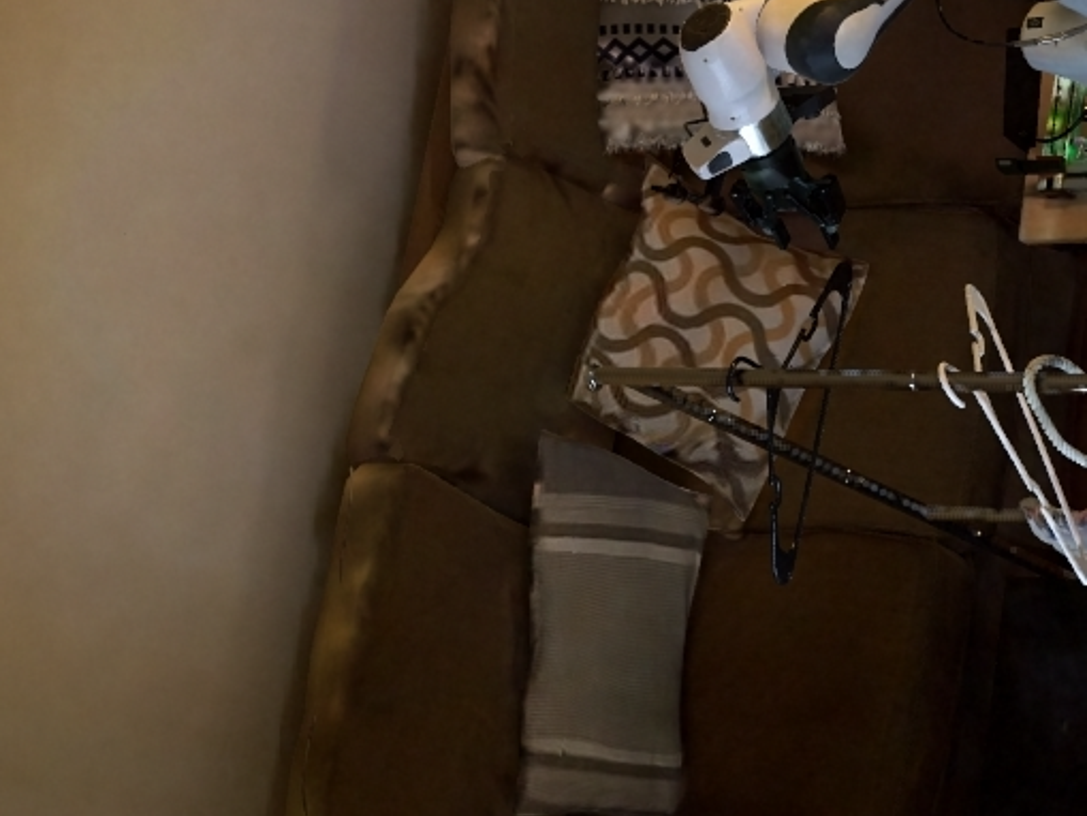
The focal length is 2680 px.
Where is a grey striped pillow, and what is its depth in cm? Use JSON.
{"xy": [628, 530], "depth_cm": 442.8}
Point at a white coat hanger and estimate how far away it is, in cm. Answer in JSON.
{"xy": [985, 402], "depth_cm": 304.1}
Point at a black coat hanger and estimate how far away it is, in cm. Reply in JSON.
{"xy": [780, 558], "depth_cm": 326.1}
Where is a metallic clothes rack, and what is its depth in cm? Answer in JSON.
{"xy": [883, 494], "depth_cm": 371.9}
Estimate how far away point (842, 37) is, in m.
3.07
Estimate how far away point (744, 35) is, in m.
3.11
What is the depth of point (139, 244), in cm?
450.3
